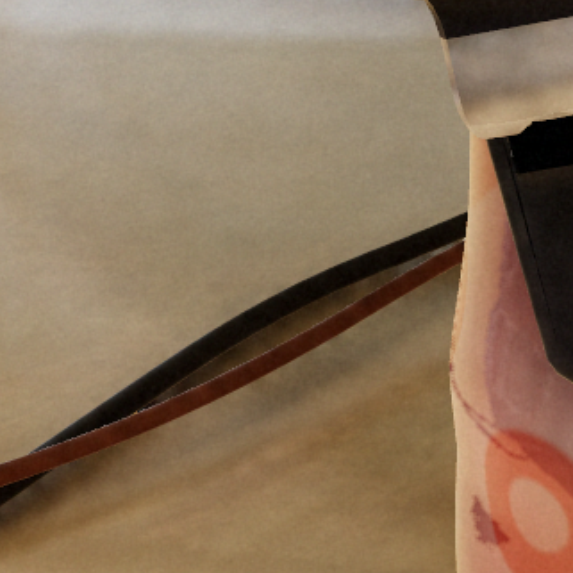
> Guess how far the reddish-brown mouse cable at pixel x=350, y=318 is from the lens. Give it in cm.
about 44.3 centimeters
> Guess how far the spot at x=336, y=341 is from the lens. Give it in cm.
about 45.5 centimeters
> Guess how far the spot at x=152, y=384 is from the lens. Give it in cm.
about 43.4 centimeters
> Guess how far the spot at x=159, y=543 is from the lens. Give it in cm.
about 39.3 centimeters
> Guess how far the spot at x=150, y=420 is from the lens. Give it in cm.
about 41.4 centimeters
